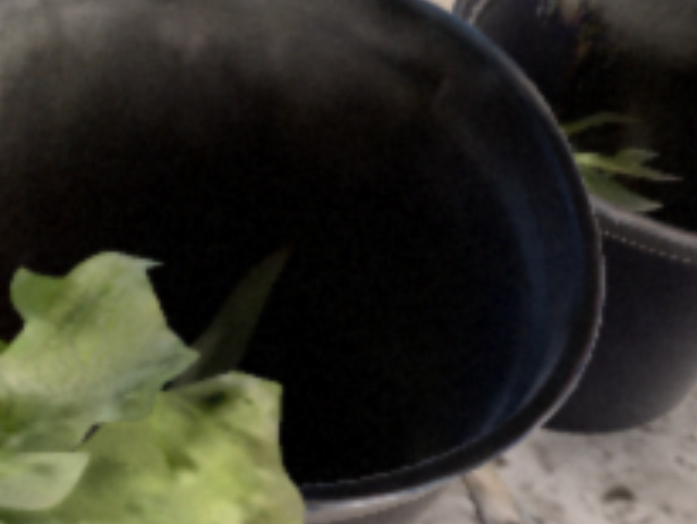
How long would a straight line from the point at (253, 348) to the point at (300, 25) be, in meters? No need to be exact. 0.09
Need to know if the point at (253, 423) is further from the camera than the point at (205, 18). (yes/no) no
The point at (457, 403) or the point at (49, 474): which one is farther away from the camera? point at (457, 403)
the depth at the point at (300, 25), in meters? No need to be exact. 0.39
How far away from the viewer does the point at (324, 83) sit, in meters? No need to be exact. 0.40
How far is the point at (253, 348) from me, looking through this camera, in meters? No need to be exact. 0.44
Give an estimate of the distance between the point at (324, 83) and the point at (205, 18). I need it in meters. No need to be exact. 0.03
